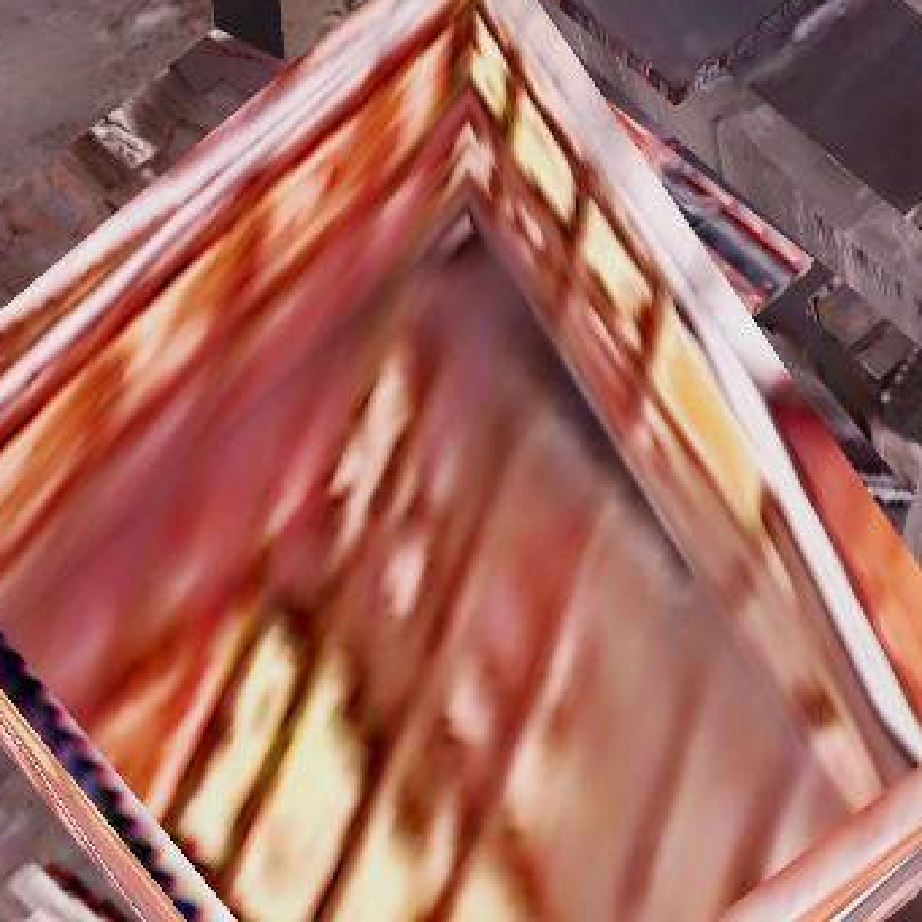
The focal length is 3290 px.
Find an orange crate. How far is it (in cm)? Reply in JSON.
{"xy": [168, 517], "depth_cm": 246.8}
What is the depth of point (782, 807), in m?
2.327
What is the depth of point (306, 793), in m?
2.353
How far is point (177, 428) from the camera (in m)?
2.436
